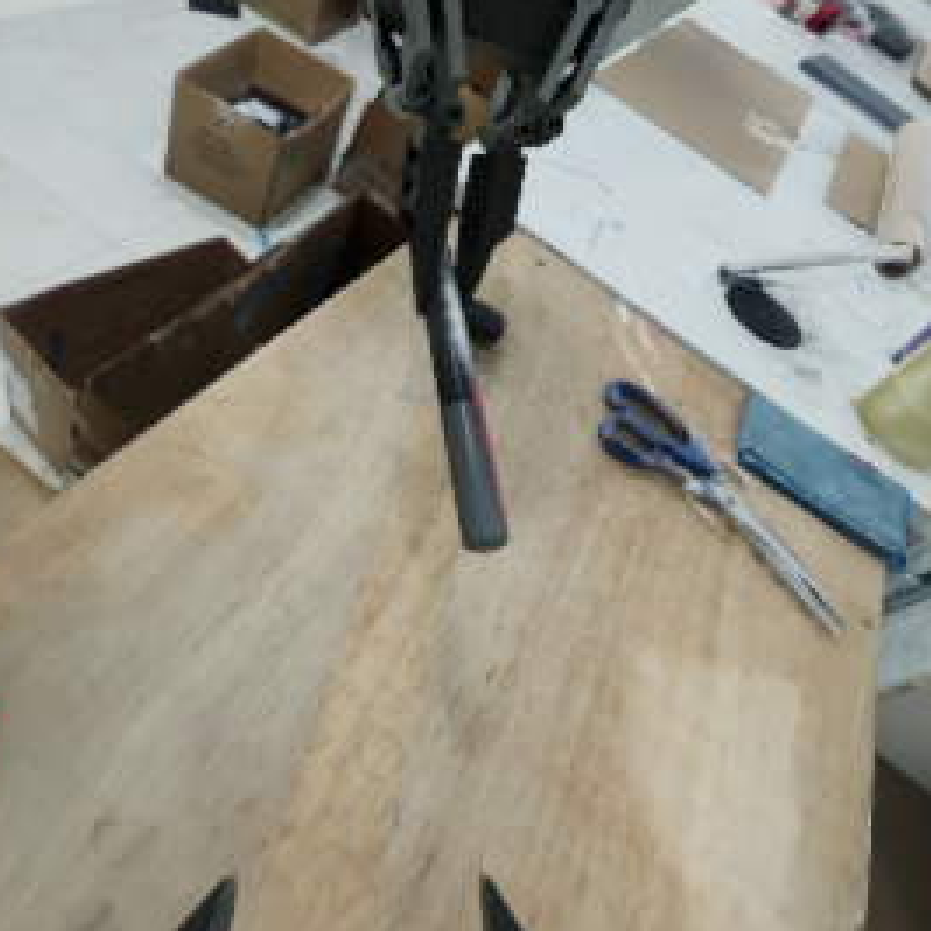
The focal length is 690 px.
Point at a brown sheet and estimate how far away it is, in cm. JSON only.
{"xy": [722, 89], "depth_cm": 108.9}
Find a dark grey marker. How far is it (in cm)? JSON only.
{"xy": [453, 344], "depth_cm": 24.0}
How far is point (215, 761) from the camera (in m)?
0.296
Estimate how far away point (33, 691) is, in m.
0.288
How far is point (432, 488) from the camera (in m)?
0.425
